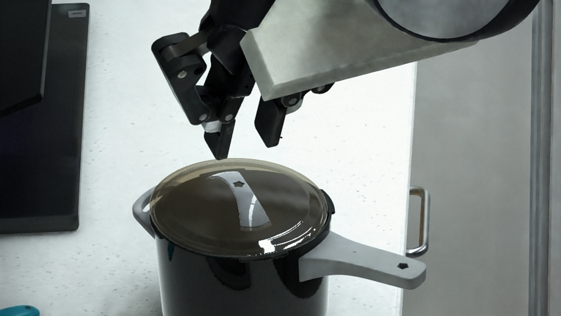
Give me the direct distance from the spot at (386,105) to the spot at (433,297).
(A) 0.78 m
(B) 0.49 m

B

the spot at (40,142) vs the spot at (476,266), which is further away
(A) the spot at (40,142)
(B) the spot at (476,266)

B

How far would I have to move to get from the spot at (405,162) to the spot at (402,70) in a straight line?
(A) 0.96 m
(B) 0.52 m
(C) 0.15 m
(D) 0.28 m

C

